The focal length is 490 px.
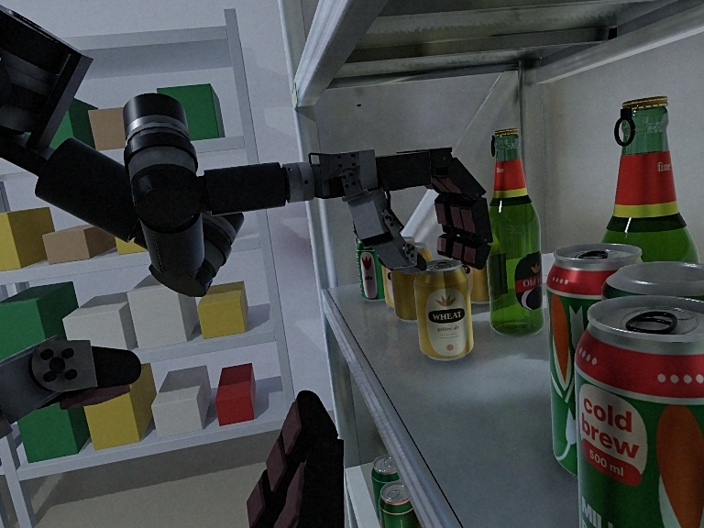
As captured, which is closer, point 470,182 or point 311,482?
point 311,482

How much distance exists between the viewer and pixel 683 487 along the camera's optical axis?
189mm

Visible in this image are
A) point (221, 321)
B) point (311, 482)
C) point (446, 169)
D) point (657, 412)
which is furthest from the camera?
point (221, 321)

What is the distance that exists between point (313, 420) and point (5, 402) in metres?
0.15

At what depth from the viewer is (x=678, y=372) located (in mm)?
184

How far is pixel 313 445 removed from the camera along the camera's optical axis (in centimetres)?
26.7

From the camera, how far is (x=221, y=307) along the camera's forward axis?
2.14 meters

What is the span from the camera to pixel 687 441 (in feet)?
0.61

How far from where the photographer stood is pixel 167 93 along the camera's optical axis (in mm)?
1957

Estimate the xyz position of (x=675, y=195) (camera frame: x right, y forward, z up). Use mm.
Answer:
(234, 355, 49)

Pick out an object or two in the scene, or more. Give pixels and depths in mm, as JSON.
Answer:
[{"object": "green bottle", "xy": [649, 210], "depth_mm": 352}]

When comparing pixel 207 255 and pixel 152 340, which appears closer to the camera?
pixel 207 255

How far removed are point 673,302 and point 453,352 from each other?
36.6 cm

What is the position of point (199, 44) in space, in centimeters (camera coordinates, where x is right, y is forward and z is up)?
(-60.9, 195.2, 87.5)

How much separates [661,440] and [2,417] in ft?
0.77

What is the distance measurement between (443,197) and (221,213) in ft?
0.97

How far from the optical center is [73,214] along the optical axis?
74.8 centimetres

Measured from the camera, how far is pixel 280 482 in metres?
0.29
